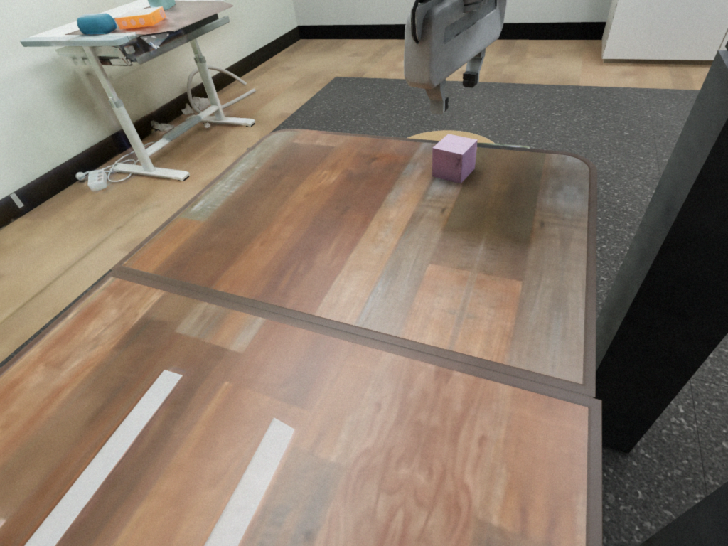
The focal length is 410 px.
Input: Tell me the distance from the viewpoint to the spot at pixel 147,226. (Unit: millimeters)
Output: ~1891 mm.
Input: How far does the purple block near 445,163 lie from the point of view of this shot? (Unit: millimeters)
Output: ~617 mm.
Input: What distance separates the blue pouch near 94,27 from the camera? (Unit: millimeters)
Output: ~1659 mm.
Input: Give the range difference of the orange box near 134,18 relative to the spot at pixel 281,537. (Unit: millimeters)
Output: ~1371 mm.
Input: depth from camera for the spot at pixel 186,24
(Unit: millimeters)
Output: ~1677 mm.
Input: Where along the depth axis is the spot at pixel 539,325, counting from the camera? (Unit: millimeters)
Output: ~422 mm.
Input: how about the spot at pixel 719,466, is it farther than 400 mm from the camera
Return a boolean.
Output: True
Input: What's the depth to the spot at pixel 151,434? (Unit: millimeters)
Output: ~381 mm.
